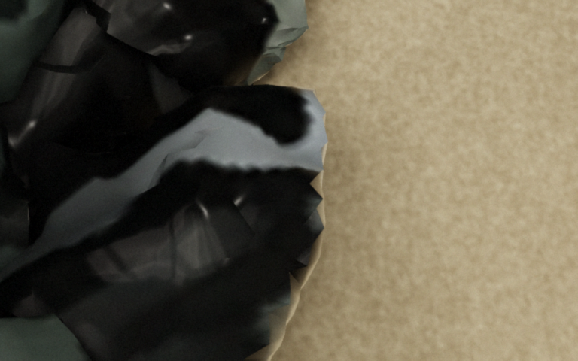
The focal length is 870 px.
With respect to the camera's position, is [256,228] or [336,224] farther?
[336,224]

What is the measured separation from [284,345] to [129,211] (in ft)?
0.453

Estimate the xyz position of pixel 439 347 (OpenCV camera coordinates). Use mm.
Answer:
(78, 86, 451)

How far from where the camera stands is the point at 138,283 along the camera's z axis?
14.01 inches

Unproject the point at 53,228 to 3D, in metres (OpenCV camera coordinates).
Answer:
(-0.104, 0.021, 0.385)

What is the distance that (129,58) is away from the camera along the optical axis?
45.1 centimetres

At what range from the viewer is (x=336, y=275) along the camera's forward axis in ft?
1.550

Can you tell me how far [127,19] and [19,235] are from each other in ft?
0.424

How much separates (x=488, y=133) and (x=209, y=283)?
0.706ft

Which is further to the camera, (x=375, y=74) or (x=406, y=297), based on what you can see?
(x=375, y=74)

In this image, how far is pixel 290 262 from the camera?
357 millimetres

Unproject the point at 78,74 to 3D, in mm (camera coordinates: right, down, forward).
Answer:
(-107, -54, 442)

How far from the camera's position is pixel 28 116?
432 mm

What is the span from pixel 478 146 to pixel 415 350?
122 mm

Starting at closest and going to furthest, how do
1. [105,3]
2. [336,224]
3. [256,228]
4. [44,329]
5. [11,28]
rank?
1. [44,329]
2. [256,228]
3. [11,28]
4. [105,3]
5. [336,224]

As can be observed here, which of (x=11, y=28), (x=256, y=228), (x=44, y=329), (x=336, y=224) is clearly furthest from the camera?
(x=336, y=224)

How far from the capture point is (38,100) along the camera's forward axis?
43.5 cm

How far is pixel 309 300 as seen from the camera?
46.9cm

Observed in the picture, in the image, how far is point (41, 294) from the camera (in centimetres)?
35.2

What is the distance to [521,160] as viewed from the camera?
48.5cm

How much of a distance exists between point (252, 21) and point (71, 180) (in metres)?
0.146

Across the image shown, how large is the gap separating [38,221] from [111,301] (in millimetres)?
79

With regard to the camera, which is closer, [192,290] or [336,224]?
[192,290]
